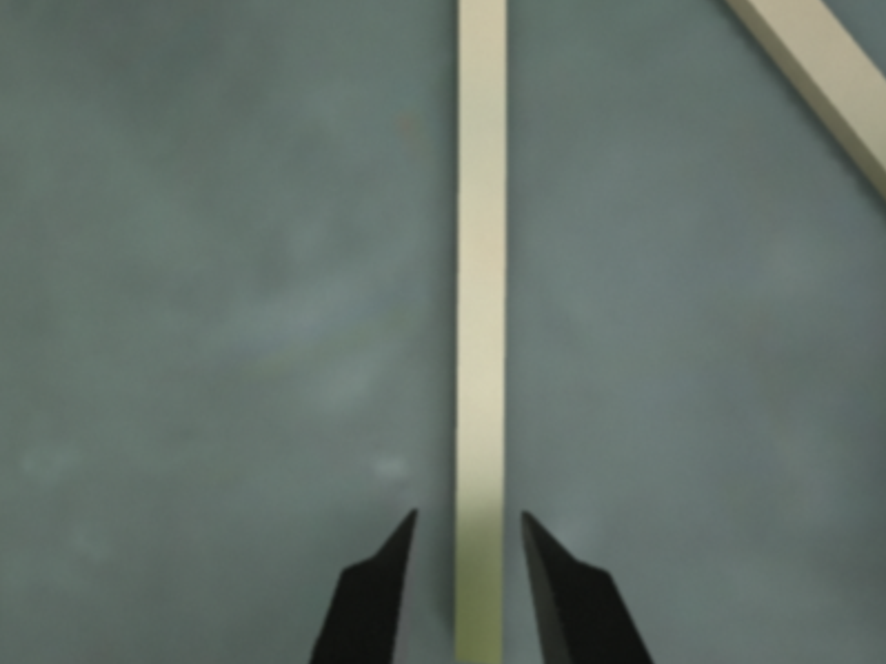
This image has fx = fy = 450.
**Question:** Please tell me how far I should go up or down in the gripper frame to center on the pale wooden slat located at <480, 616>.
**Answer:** Down by 0.040 m

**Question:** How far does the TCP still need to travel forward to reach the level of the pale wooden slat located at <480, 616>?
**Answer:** 0.011 m

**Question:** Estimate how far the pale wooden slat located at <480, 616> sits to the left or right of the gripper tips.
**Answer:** Right by 0.004 m

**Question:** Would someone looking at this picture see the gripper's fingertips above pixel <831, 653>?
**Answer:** Yes

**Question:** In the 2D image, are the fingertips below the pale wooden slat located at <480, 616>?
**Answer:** No

